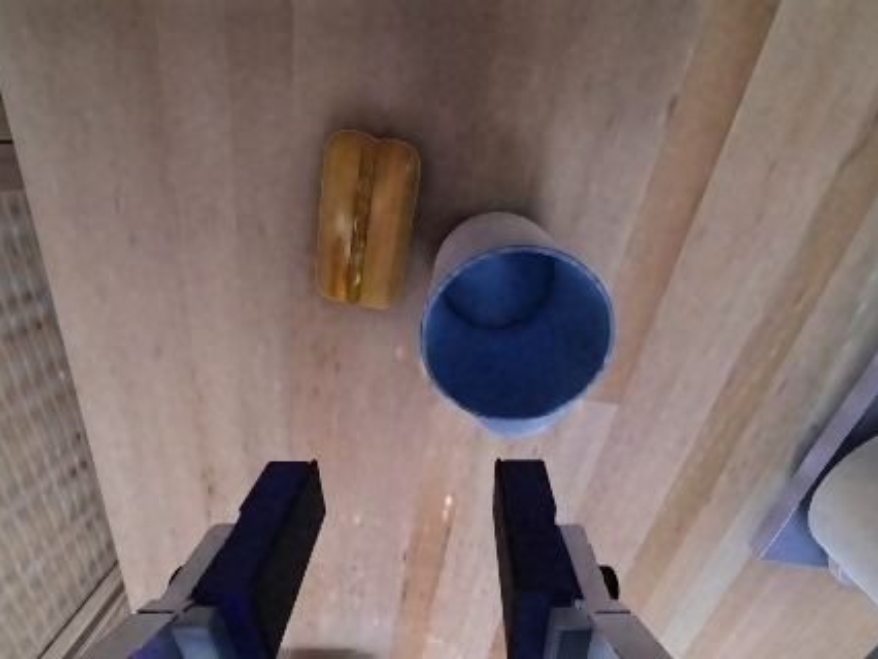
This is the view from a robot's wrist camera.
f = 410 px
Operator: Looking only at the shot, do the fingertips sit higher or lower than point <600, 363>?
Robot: lower
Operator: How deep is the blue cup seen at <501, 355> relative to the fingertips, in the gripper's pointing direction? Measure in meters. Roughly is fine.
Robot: 0.13 m
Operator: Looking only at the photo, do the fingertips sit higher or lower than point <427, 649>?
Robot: higher
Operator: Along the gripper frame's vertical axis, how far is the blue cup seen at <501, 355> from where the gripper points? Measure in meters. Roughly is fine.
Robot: 0.03 m down
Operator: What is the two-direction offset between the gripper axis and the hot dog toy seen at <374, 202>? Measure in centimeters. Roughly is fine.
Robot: 3 cm to the left, 5 cm up
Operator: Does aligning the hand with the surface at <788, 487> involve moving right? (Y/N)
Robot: Y
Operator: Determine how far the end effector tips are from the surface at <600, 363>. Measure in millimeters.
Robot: 104 mm
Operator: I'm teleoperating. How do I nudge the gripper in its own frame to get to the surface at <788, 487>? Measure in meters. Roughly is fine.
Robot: 0.28 m to the right, 0.17 m down, 0.17 m forward
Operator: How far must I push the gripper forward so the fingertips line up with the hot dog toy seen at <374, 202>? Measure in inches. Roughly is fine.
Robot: 6 in
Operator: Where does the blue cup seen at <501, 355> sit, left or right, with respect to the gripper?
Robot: right
